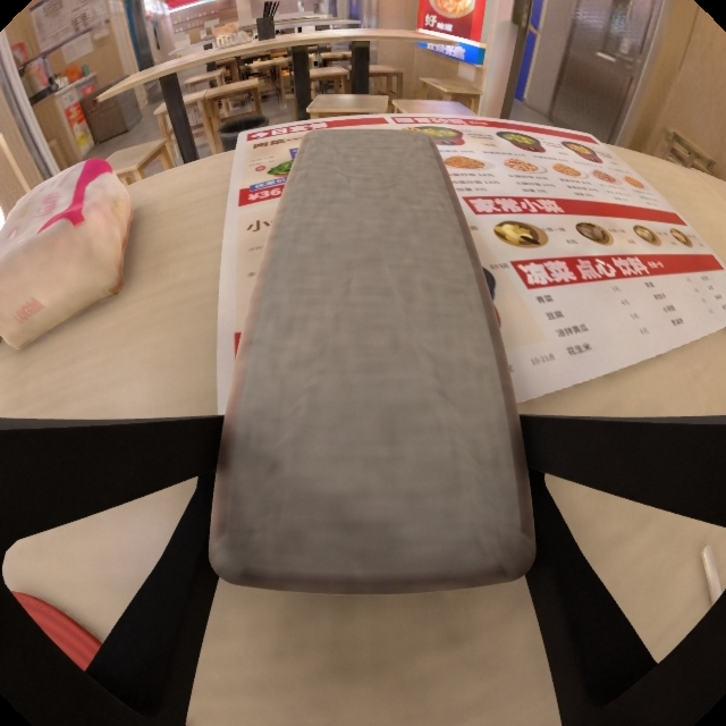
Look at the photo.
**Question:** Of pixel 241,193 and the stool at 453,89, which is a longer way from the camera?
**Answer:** the stool at 453,89

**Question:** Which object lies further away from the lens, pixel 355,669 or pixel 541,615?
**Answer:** pixel 355,669

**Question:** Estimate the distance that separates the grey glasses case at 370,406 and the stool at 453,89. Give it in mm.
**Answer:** 1980 mm

